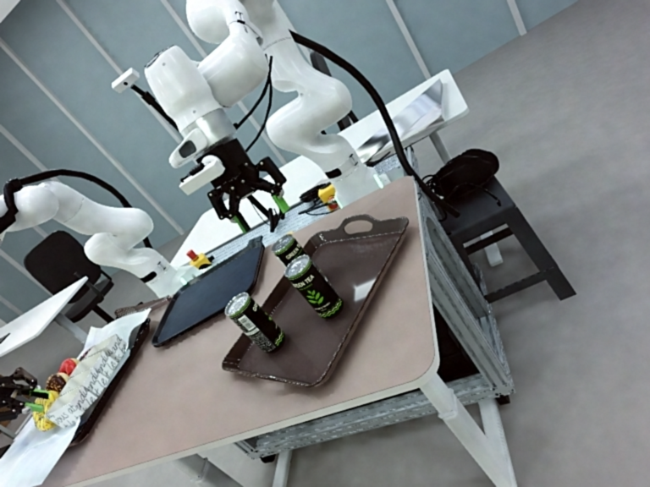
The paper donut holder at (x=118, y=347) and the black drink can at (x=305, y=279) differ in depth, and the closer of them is the black drink can.
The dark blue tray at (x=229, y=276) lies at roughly 46.8 inches from the camera.
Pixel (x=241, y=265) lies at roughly 47.0 inches from the camera.
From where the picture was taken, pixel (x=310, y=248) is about 40.2 inches away.
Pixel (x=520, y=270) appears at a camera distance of 72.4 inches.
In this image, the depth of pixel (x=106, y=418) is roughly 39.6 inches.
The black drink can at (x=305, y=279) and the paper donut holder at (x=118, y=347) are 28.8 inches apart.
